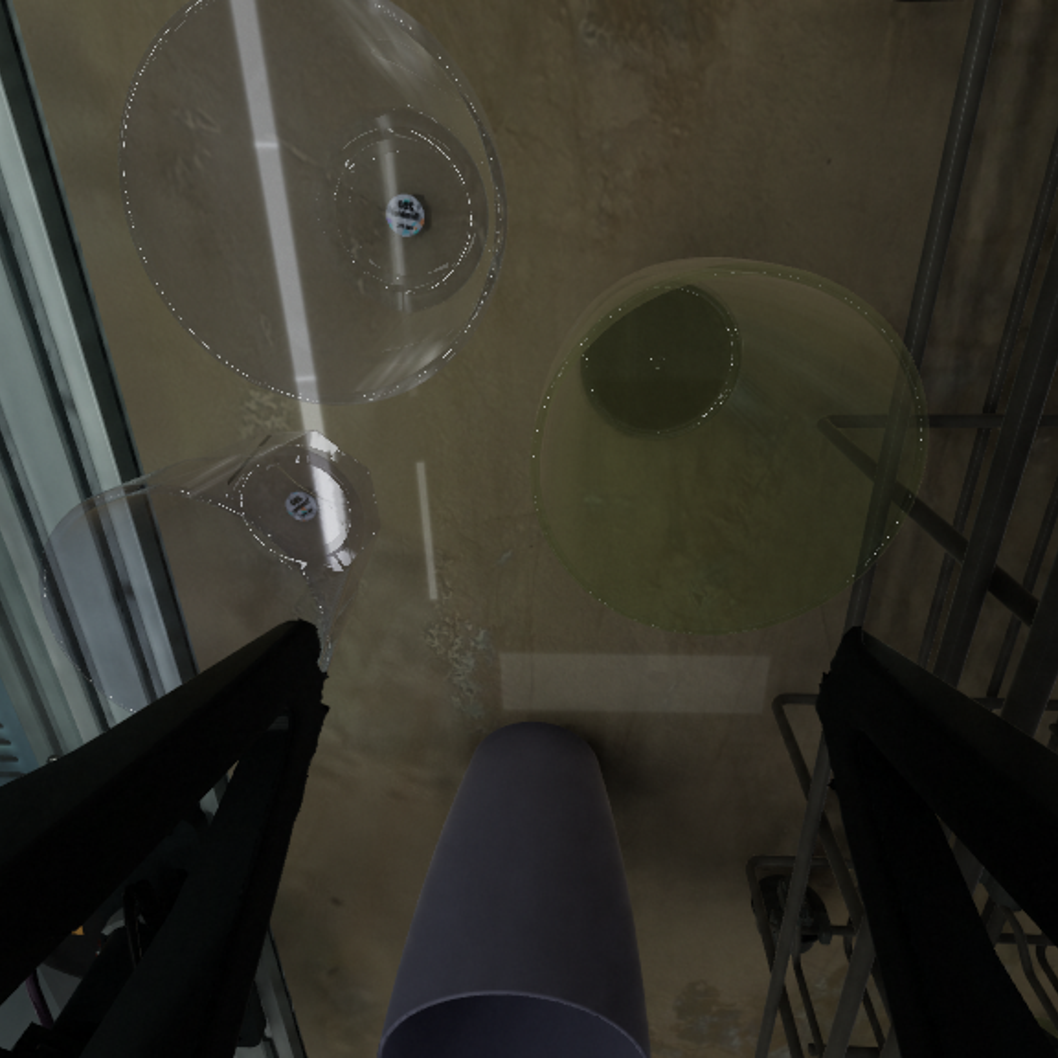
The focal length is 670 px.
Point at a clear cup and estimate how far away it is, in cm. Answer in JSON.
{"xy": [373, 182], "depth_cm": 21.2}
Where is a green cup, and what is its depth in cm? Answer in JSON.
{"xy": [765, 381], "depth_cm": 21.2}
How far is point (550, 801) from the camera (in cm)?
25.8
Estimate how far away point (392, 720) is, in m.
0.315
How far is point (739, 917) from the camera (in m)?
0.359
